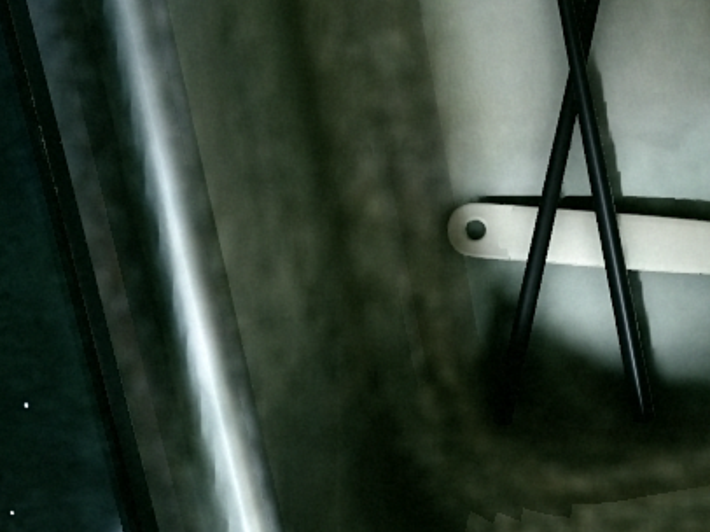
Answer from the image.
Question: Depth-wise, which is further back, the point at (27, 77) or the white utensil seen at (649, 251)?
Answer: the white utensil seen at (649, 251)

Question: Who's farther from the camera here, the point at (679, 226) or the point at (97, 16)?
Answer: the point at (679, 226)

Question: how far away is the black chopstick seen at (640, 408) from the white utensil seen at (649, 251)
Give it in cm.
Answer: 5.9 cm

Question: For the log: distance between the point at (97, 16) and the point at (0, 508) in cm?
Answer: 9.6 cm

Question: How far from the camera would you say the point at (383, 84) is in cm?
Answer: 39.5 cm

Question: Find the distance between the point at (100, 123) and the point at (41, 312). Give it in cm.
Answer: 4.4 cm

Question: How far would I have to move to get from the point at (383, 84) to the point at (679, 226) in a straight line in cm?
Answer: 12.3 cm

Question: Is the black chopstick seen at (640, 408) more than 20 cm from where the picture was taken? (yes/no)
Answer: yes

